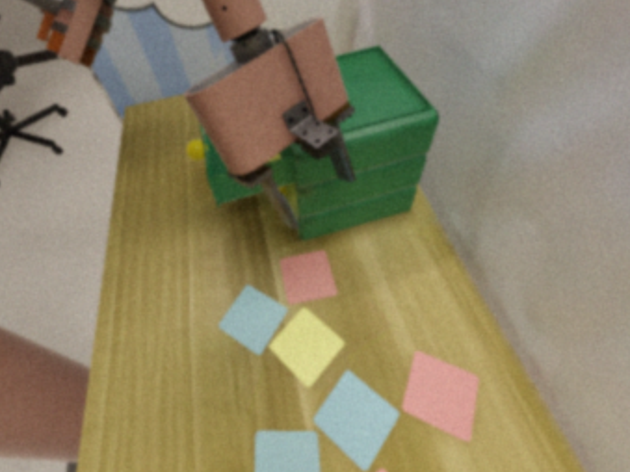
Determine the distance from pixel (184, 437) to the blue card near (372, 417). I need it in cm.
23.8
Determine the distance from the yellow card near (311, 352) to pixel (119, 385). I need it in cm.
27.7
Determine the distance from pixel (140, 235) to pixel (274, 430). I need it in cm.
39.2
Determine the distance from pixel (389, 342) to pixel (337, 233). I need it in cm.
18.5
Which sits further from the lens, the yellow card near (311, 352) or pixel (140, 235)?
pixel (140, 235)
